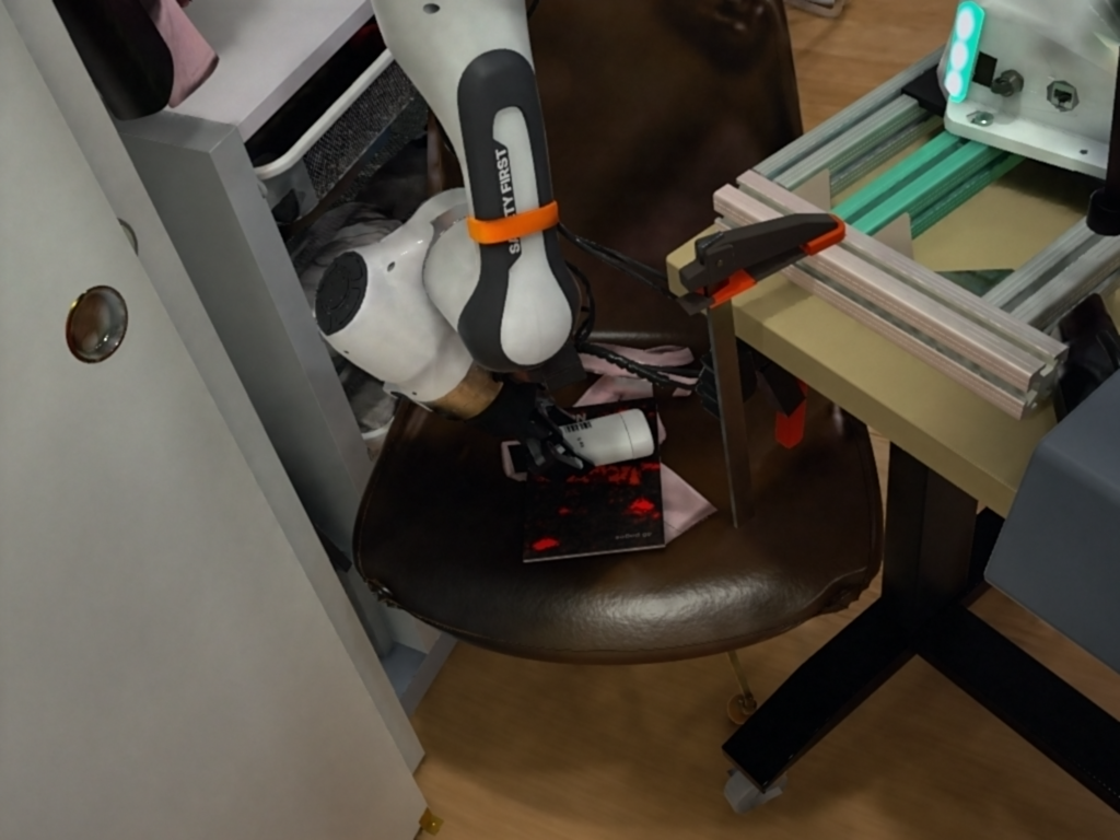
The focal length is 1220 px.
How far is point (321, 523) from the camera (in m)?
1.50
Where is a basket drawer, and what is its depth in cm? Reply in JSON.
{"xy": [289, 166], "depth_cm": 112.9}
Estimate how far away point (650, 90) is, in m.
1.28
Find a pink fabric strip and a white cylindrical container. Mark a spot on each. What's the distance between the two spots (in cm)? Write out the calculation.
Pink fabric strip: pixel (675, 492), depth ≈ 123.4 cm
White cylindrical container: pixel (628, 432), depth ≈ 122.6 cm
Difference in the image plane ≈ 7.7 cm
Depth difference = 123.4 − 122.6 = 0.8 cm
Distance = √(difference in the image plane² + depth difference²) = √(7.7² + 0.8²) = 7.7 cm
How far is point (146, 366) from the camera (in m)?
0.90
